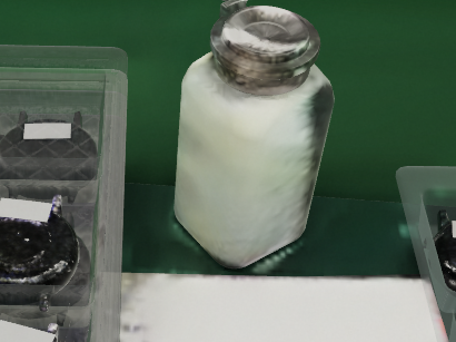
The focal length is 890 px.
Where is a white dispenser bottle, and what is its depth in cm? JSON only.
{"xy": [243, 140], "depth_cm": 32.5}
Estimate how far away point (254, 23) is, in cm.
33.0
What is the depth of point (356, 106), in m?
0.46
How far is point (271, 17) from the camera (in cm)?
33.0
